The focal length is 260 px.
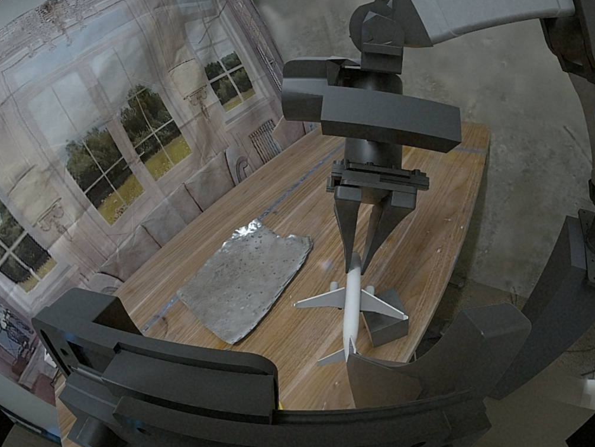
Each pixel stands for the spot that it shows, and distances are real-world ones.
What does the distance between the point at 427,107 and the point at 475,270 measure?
4.226 feet

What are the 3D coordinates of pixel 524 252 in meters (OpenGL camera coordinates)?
(0.996, -0.126, -0.810)

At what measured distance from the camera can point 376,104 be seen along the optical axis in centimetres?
14.0

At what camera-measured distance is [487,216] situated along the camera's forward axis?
2.872ft

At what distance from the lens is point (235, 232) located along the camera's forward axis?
621mm

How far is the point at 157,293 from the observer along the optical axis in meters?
0.56

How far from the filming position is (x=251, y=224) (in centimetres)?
62.6

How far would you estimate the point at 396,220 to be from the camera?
0.21 meters

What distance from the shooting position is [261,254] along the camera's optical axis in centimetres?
55.3

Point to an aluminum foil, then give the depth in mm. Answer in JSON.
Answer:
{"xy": [232, 290], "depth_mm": 493}

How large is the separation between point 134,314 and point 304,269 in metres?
0.45

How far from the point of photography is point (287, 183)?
0.77m

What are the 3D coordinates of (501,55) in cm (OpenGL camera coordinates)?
(62.5, 51.5, -48.9)

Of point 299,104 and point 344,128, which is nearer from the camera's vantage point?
point 344,128

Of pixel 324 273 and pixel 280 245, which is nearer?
pixel 324 273

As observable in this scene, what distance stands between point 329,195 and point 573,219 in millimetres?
591

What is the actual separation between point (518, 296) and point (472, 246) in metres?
0.42

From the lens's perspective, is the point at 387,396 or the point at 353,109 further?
the point at 353,109
